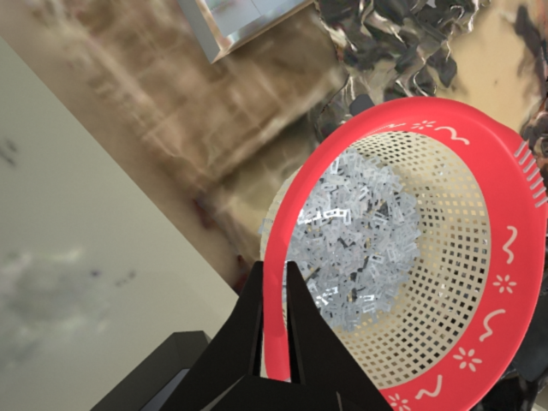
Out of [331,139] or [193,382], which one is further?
[331,139]

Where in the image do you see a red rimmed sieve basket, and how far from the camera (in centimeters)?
(476, 146), 17.2 centimeters

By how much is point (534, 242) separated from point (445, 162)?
6.0 cm

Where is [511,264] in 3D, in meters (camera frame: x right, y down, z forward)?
(0.130, 0.032, 0.194)

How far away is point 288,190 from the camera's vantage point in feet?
0.430

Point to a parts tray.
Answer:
(199, 19)

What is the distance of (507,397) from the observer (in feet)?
1.147

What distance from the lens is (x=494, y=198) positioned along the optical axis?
0.623 feet

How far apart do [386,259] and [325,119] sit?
4.38 inches

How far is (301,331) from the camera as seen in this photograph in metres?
0.095

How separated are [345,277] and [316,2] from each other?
0.196 m

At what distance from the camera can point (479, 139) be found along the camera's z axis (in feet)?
0.549

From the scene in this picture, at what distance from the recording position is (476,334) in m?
0.198

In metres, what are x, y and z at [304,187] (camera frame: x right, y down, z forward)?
(0.011, -0.006, 0.129)

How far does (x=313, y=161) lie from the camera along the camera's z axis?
0.130 metres

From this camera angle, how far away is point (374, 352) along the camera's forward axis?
0.212m

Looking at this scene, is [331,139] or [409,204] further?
[409,204]

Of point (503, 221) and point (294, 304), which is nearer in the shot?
point (294, 304)

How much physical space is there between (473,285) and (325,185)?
107mm
